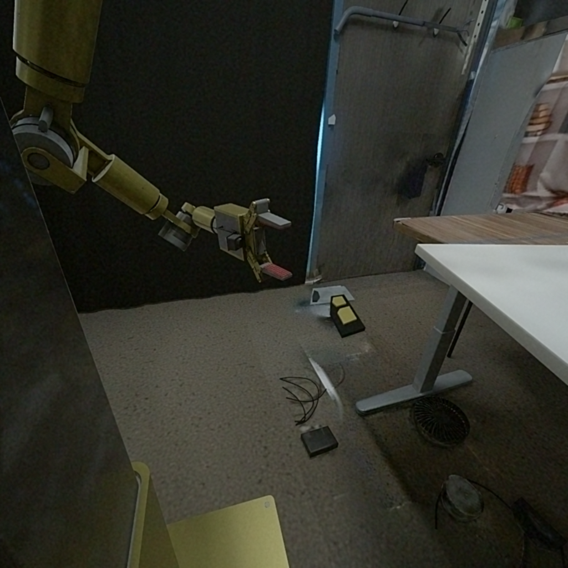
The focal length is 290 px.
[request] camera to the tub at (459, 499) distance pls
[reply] approximately 92 centimeters
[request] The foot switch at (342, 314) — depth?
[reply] approximately 188 centimeters
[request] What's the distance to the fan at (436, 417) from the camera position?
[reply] approximately 117 centimeters
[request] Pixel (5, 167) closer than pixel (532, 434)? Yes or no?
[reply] yes
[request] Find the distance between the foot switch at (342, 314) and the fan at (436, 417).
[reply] approximately 82 centimeters
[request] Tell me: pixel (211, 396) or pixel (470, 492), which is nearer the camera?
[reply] pixel (470, 492)
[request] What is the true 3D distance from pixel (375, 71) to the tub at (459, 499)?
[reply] approximately 220 centimeters
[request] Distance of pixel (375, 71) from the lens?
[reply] approximately 179 centimeters
